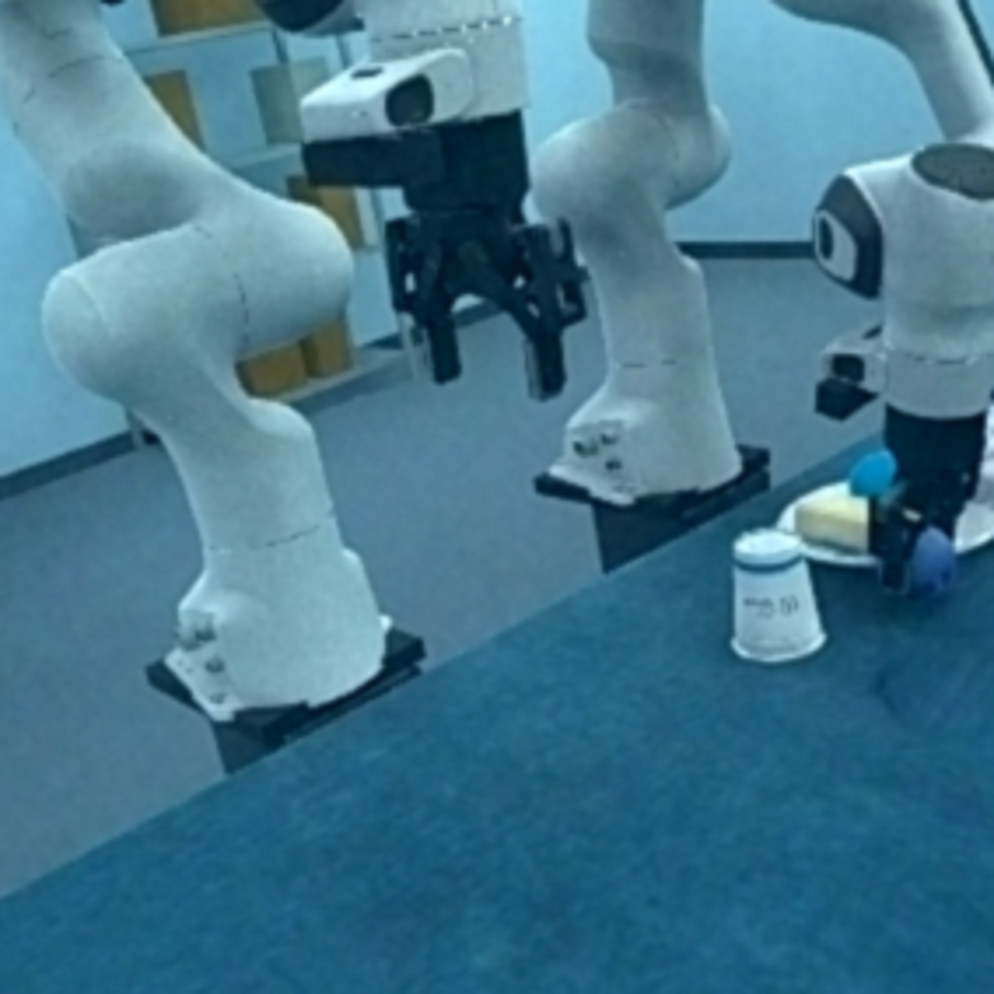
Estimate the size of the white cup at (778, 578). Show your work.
Real size: about 10.5 cm
Endpoints: (778, 529), (778, 661)
Size in pixels = 661 - 529 = 132 px
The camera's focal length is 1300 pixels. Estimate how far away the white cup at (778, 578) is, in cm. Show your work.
Depth = focal length * real size / size in pixels = 1300 * 10.5 / 132 = 103.4 cm
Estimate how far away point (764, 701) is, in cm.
97.5
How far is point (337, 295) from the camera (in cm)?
104.6
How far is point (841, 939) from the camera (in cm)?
72.5
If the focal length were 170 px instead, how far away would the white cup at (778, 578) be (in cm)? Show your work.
Depth = focal length * real size / size in pixels = 170 * 10.5 / 132 = 13.5 cm
